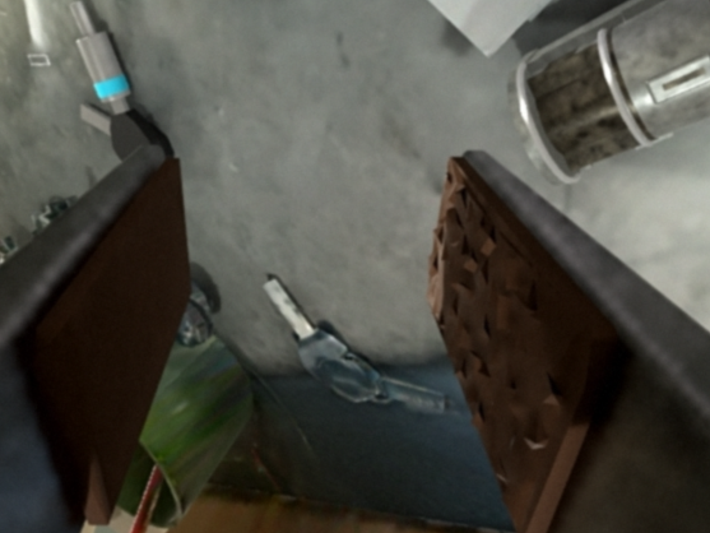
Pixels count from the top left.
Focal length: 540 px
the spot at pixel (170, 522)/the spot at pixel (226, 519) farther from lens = The spot at pixel (226, 519)
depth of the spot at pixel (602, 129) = 11.5 cm
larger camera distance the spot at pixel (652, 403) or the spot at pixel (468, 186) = The spot at pixel (468, 186)
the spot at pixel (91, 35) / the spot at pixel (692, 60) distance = 17.4 cm
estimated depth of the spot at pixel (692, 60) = 9.8 cm
